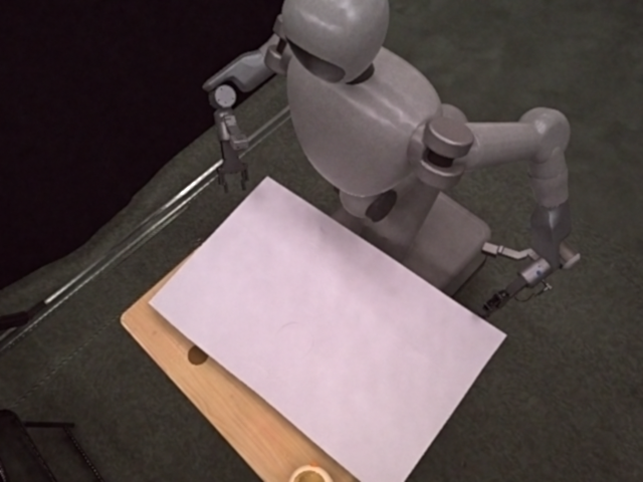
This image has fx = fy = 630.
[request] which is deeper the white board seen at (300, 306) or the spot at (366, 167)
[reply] white board seen at (300, 306)
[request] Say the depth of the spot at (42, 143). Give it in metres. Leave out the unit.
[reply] 2.05
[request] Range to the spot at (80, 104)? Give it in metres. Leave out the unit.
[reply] 2.15
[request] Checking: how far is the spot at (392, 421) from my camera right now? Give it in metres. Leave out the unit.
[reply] 1.49
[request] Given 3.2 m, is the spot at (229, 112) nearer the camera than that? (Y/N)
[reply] Y
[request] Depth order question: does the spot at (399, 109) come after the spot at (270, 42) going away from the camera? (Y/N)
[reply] N
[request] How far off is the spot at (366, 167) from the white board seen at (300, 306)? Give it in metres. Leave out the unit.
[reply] 0.47
